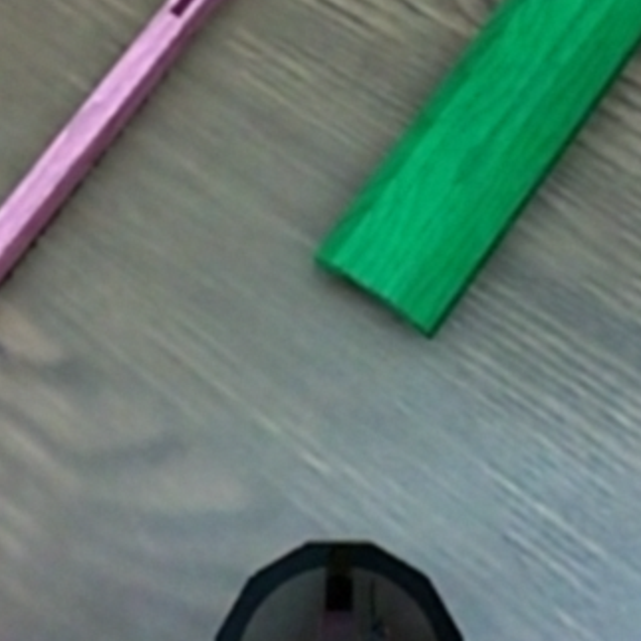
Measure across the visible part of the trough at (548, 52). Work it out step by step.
True span ≈ 3.8 cm
Edge pixels: (494, 13), (605, 93)
Span in pixels = sqrt((605 - 494)^2 + (93 - 13)^2) = 137 px
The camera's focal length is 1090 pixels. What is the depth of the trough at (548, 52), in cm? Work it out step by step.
Distance from the camera = focal length * true span / span in pixels = 1090 * 3.8 / 137 = 30.2 cm
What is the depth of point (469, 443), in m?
0.273
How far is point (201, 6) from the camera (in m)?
0.331
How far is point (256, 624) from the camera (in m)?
0.149
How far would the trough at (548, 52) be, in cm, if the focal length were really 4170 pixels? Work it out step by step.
Distance from the camera = focal length * true span / span in pixels = 4170 * 3.8 / 137 = 115.7 cm
